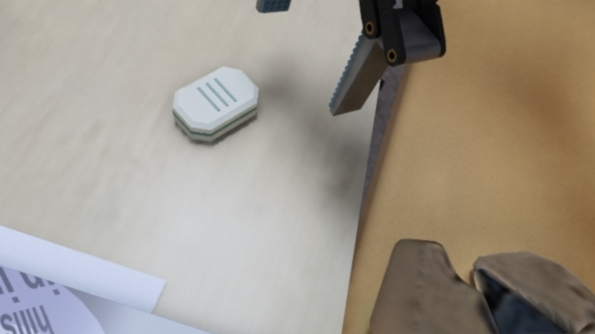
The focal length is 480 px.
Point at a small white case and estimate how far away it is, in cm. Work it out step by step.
Pixel: (193, 111)
Edges: (179, 125), (251, 81)
Size in pixels = √((251 − 179)² + (125 − 81)²) = 84 px
True size ≈ 6.7 cm
Depth = focal length × true size ÷ size in pixels = 480 × 6.7 ÷ 84 = 38.3 cm
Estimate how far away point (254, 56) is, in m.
0.42
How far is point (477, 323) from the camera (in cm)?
60.1
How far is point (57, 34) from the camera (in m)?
0.38
